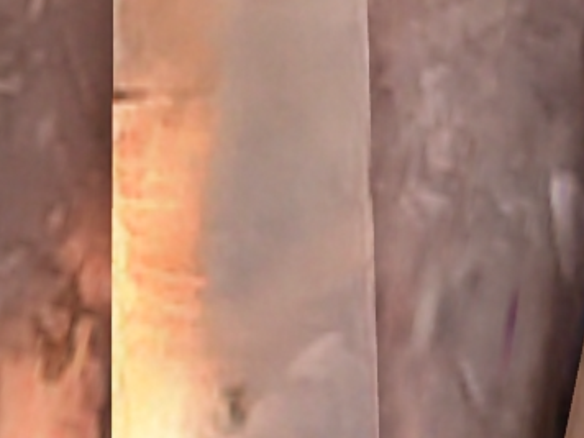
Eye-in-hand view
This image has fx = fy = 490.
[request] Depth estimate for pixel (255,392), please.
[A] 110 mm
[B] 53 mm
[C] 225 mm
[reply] [A] 110 mm
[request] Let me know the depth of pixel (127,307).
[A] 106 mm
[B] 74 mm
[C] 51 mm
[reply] [A] 106 mm
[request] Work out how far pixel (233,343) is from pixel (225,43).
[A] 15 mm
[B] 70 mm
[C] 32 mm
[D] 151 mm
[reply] [B] 70 mm
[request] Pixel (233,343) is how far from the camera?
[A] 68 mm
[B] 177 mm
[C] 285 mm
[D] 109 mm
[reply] [D] 109 mm
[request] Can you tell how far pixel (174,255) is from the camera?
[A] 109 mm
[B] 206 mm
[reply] [A] 109 mm
